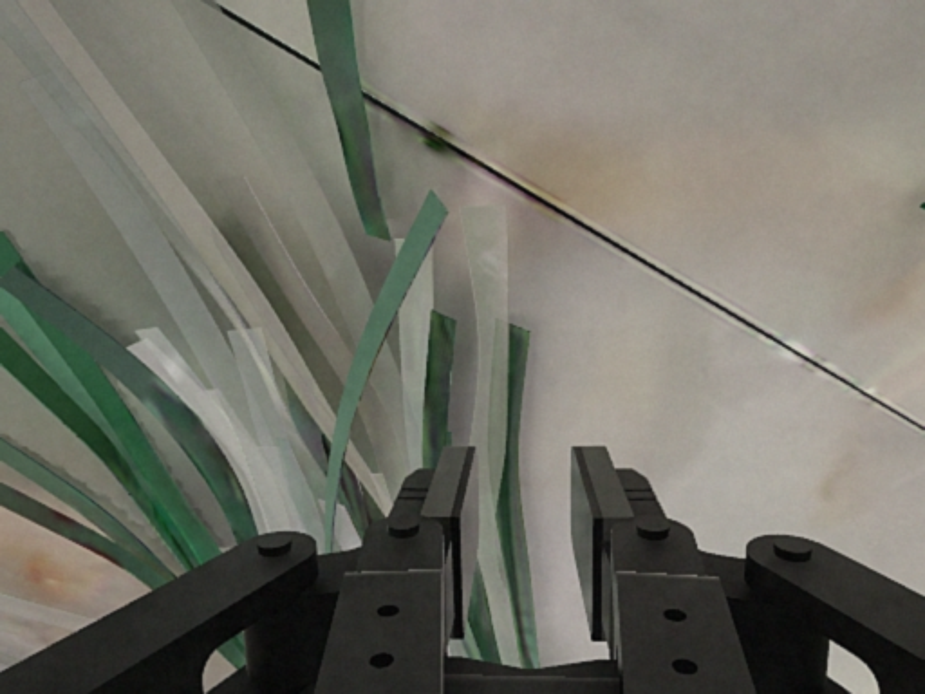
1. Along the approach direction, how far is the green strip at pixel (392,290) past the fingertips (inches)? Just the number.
1.4
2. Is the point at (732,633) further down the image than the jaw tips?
Yes
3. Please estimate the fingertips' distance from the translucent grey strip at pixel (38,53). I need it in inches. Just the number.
5.3
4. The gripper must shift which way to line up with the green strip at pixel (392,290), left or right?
left
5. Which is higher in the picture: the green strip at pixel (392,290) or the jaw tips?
The green strip at pixel (392,290)
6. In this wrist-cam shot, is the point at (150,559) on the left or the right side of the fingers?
left
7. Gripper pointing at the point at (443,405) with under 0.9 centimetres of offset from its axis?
No
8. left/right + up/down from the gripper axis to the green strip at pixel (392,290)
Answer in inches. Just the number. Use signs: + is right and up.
(-1.3, 1.5)
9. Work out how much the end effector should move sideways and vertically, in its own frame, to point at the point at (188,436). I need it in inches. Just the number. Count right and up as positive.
(-4.2, -0.7)
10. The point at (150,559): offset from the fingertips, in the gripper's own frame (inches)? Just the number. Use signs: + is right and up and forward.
(-5.6, -3.1, 4.6)
